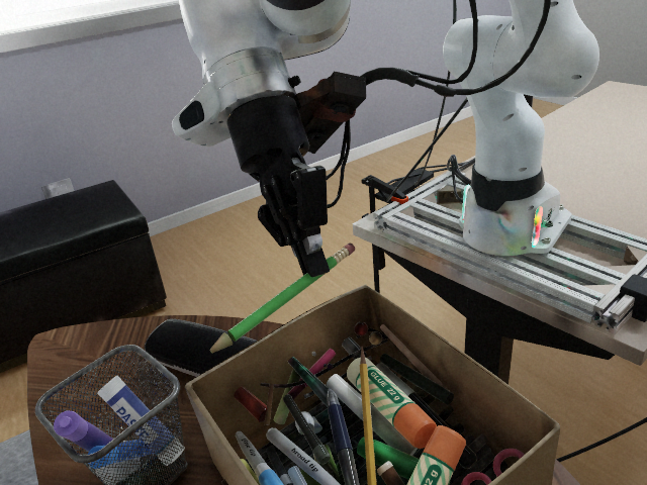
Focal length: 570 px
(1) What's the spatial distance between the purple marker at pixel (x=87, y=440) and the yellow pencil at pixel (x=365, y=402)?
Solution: 8.7 inches
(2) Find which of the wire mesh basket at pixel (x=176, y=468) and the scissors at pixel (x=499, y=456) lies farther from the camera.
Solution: The wire mesh basket
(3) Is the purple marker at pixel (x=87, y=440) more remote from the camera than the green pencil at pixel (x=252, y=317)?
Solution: No
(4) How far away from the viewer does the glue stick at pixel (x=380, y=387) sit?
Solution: 19.3 inches
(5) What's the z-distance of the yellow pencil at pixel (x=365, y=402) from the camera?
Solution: 18.9 inches
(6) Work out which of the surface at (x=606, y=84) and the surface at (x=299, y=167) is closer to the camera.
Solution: The surface at (x=299, y=167)
